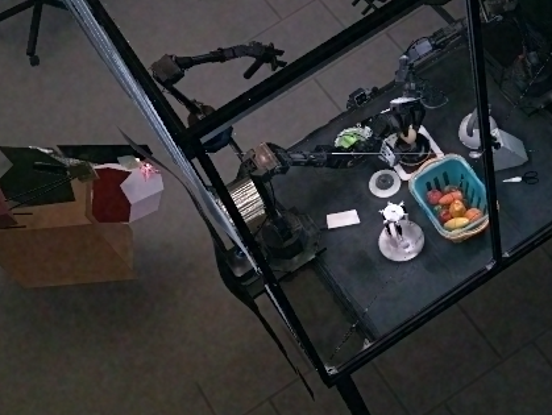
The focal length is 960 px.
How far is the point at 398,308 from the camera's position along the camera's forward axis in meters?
2.802

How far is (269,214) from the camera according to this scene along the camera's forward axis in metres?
2.804

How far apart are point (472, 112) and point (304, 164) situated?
0.694 meters

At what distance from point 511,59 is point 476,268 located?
0.761 metres

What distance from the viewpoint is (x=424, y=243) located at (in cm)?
288.3

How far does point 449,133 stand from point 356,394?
2.849ft

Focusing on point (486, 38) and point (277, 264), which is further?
point (486, 38)

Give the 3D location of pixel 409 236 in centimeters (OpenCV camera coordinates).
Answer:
(40.2, 8.8, 289.8)

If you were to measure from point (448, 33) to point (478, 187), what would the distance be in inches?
18.03

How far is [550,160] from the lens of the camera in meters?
2.916

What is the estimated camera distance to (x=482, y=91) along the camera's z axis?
6.744 ft

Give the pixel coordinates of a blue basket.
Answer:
(448,161)

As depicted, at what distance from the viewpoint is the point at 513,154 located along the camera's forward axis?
2.872 meters

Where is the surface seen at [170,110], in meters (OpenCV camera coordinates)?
(-0.185, -0.171, 1.693)

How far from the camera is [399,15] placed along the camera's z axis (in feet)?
5.691

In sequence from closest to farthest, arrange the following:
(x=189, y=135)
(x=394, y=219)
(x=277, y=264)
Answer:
(x=189, y=135)
(x=394, y=219)
(x=277, y=264)

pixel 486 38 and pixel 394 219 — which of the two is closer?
pixel 394 219

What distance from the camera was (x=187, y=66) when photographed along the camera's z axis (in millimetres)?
2949
